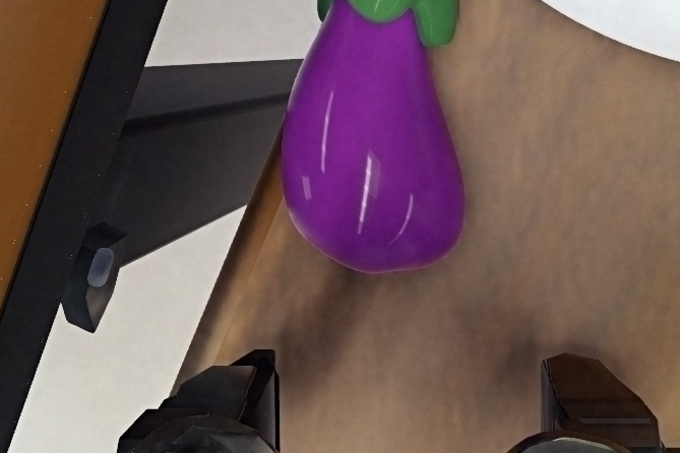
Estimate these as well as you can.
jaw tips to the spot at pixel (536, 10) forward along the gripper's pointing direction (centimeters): 0.8
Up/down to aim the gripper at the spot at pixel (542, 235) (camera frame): up
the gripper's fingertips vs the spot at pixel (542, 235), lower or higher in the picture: lower
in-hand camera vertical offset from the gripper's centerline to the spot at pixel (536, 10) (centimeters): up: 8.1
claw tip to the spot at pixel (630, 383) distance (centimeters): 4.6
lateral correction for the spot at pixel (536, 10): right
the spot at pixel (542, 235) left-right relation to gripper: right
